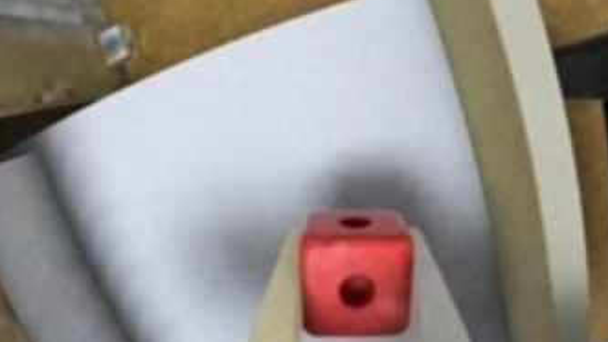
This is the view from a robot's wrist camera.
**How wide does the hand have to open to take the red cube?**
Roughly 34 mm.

